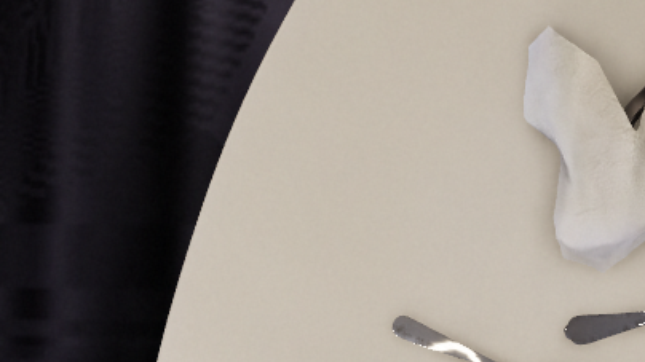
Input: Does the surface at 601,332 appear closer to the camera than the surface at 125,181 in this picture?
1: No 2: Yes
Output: 2
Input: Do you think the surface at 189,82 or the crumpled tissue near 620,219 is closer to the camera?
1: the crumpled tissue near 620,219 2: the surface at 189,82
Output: 1
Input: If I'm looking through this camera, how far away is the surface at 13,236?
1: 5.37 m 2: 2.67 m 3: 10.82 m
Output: 2
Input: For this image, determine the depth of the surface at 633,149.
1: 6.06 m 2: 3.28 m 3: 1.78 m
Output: 3
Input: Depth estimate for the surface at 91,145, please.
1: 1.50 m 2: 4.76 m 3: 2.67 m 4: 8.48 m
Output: 3
